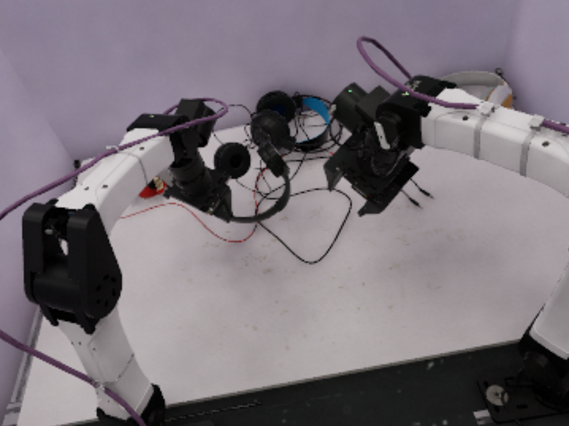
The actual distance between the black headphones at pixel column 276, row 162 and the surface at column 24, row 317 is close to 24.4 inches.
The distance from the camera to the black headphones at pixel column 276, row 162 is 38.1 inches.
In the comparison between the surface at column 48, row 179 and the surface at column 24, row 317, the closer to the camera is the surface at column 24, row 317.
